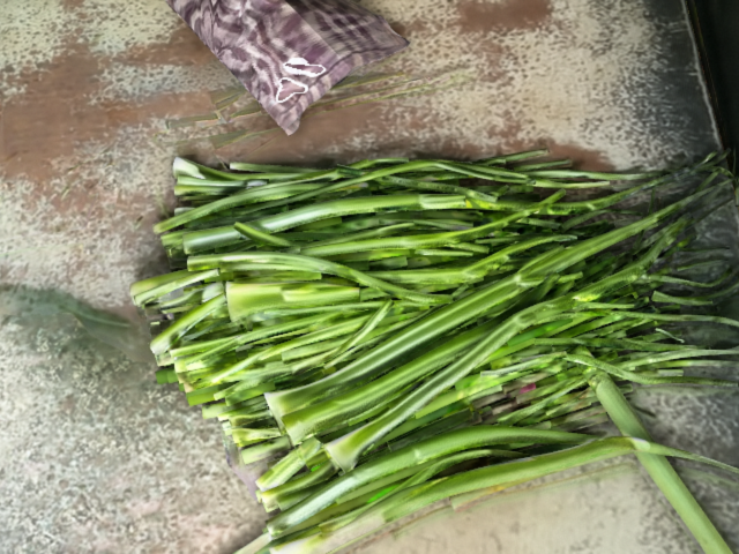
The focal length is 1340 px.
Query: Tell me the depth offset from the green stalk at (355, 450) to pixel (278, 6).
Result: 5.7 in
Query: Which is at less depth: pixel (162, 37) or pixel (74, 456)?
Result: pixel (74, 456)
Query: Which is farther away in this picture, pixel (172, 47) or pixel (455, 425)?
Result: pixel (172, 47)
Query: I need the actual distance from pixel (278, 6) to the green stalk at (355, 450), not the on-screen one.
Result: 13.6 in
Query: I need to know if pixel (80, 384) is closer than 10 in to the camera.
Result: no
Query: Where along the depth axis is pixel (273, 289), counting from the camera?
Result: 34.1 in
